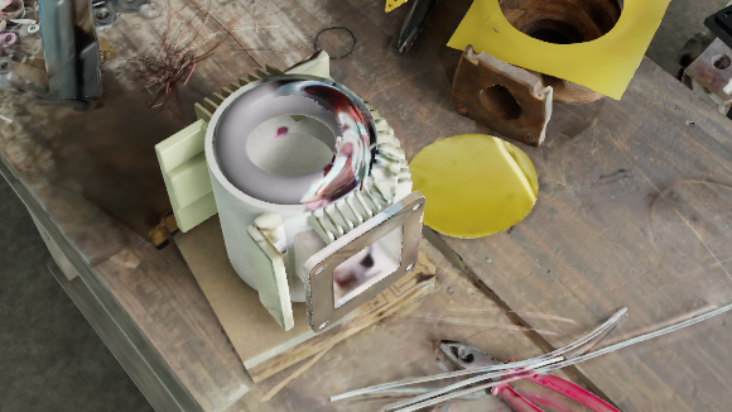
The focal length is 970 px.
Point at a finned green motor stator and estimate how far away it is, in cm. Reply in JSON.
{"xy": [351, 197], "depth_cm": 99.7}
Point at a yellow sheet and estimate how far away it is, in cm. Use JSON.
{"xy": [615, 63], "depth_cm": 118.5}
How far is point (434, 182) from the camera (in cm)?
124.3
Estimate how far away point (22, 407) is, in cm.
215.9
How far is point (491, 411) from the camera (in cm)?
108.2
